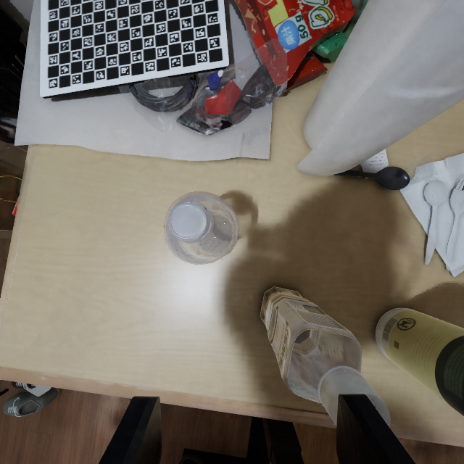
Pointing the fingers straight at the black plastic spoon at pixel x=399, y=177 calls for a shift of 0.260m to the right and 0.120m up.
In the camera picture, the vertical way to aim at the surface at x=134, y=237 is up.
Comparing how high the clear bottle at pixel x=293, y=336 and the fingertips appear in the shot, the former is higher.
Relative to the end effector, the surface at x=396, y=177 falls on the right.
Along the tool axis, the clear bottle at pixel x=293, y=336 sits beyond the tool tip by 0.104m.
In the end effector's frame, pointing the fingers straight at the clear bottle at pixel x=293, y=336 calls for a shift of 0.045m to the right and 0.037m down.
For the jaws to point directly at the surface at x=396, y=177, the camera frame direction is up.
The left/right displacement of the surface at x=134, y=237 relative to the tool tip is 0.162m to the left.
